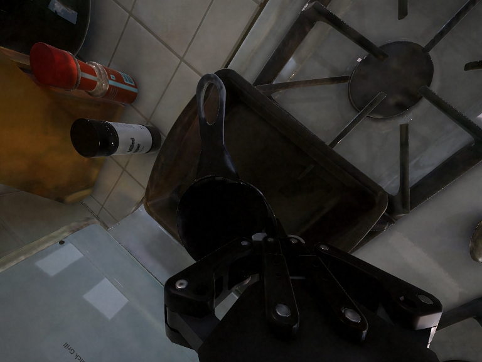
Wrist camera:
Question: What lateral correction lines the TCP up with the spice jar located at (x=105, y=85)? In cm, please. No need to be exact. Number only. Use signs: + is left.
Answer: +21

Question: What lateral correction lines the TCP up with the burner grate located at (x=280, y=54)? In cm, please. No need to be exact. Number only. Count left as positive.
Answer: -2

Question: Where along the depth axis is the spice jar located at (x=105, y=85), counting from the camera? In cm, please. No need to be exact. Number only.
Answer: 25

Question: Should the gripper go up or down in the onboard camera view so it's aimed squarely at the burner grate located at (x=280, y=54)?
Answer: up

